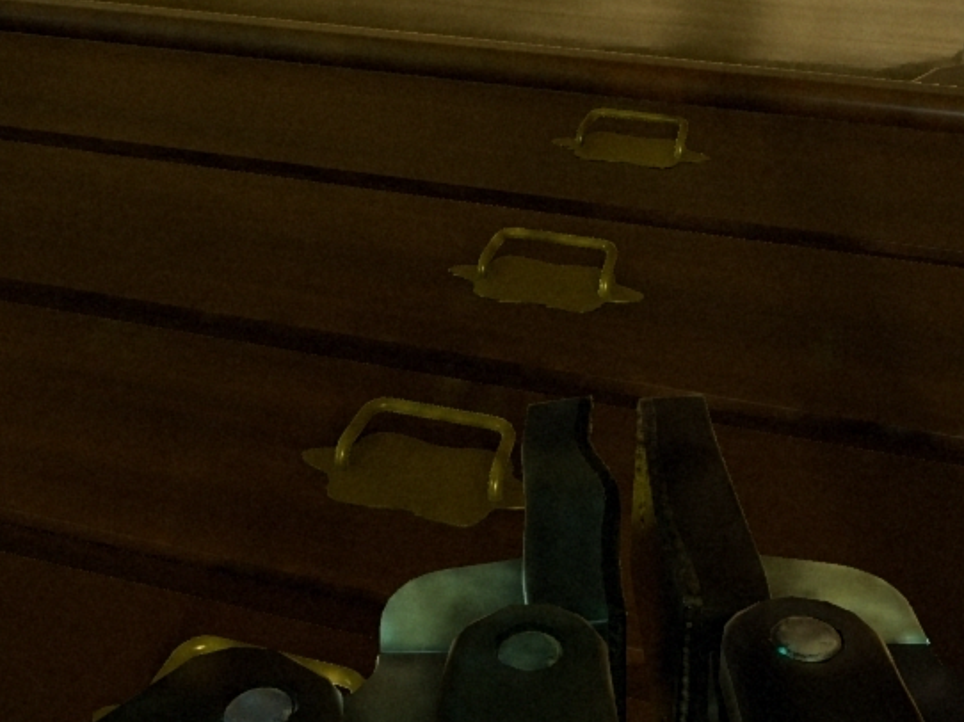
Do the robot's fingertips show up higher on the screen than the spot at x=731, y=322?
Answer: no
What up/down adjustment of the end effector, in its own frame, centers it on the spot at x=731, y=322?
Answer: 0.153 metres down
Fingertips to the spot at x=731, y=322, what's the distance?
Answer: 0.430 metres
